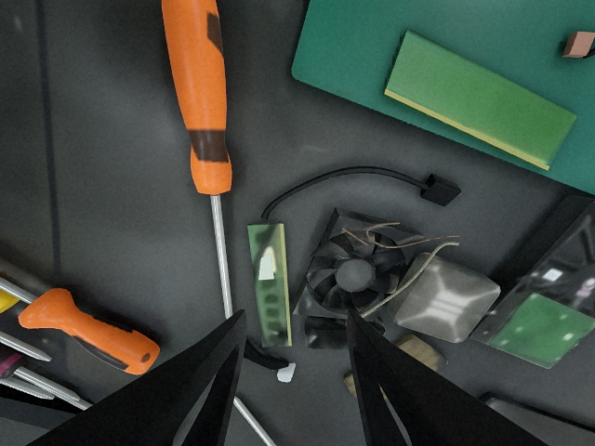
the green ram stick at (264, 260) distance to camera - 8.0 inches
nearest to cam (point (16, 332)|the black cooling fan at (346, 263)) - the black cooling fan at (346, 263)
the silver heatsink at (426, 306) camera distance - 8.0 inches
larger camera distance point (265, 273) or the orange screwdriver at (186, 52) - point (265, 273)
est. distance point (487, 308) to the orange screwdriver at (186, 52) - 11.7 inches
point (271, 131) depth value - 6.8 inches
